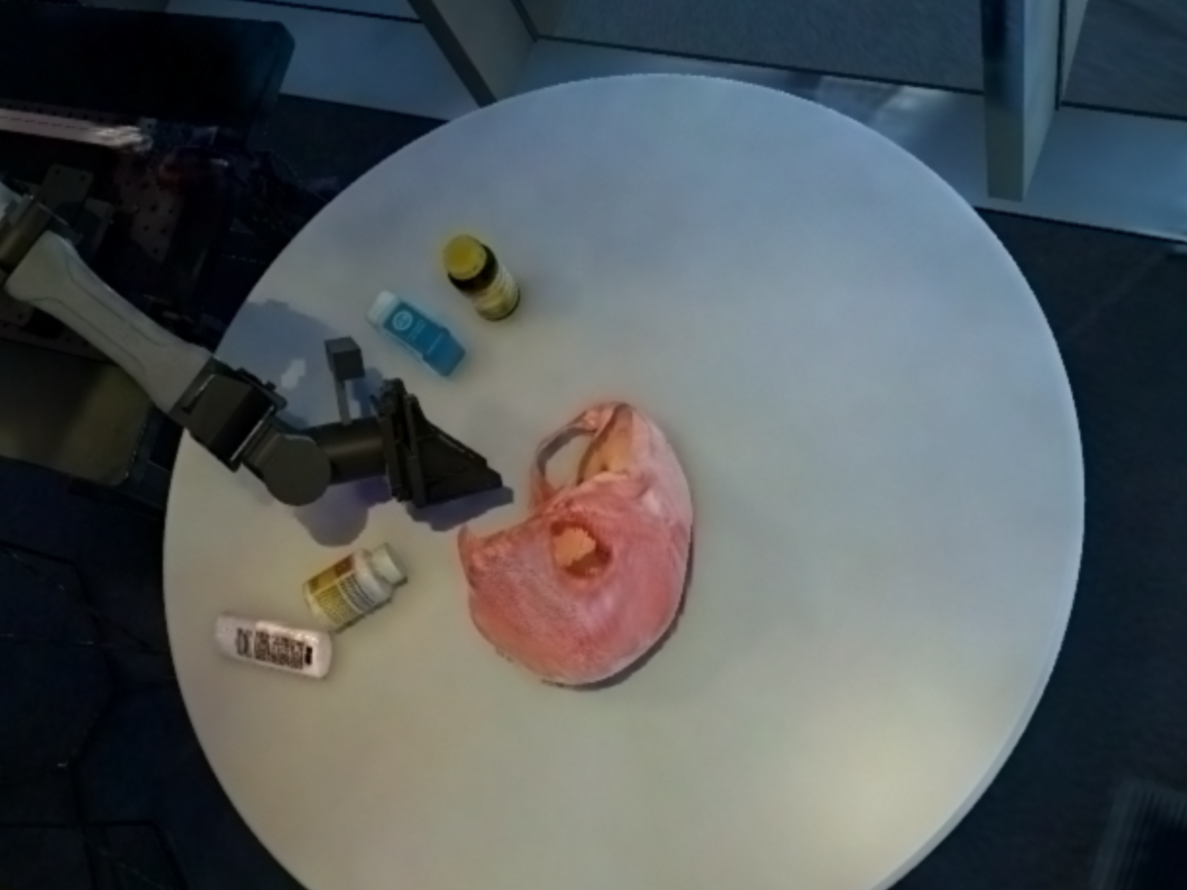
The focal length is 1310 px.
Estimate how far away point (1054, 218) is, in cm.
221.4
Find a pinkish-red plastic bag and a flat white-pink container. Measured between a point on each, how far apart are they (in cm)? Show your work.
Pinkish-red plastic bag: at (522, 563), depth: about 105.2 cm
Flat white-pink container: at (288, 650), depth: about 128.0 cm
Offset in the image plane: about 24.2 cm
Depth offset = 128.0 - 105.2 = 22.8 cm
Total distance = sqrt(offset in the image plane^2 + depth offset^2) = sqrt(24.2^2 + 22.8^2) = 33.2 cm
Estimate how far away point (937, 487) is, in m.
1.14
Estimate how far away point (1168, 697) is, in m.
1.98
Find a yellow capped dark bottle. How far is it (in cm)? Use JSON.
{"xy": [483, 295], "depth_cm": 127.2}
